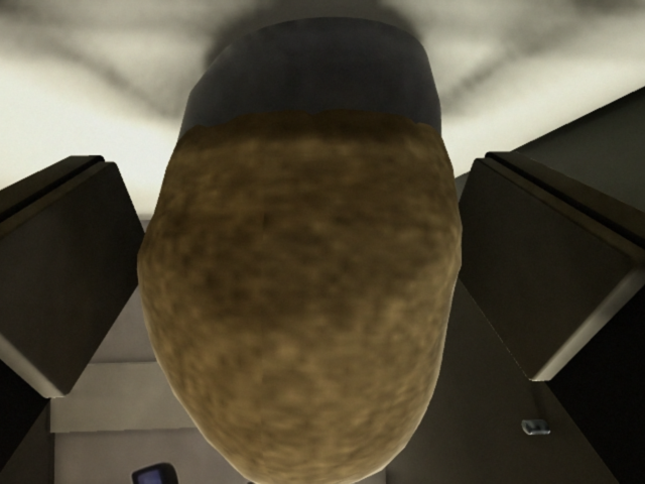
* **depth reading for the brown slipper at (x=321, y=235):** 1.4 in
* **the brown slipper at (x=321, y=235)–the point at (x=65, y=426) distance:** 16.8 in
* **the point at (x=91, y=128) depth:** 3.4 in
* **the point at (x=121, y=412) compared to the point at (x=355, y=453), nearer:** the point at (x=355, y=453)
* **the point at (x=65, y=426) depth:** 11.2 in
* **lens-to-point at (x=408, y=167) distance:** 1.5 in
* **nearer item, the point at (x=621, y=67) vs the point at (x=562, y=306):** the point at (x=562, y=306)
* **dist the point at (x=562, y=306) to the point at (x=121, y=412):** 15.7 in
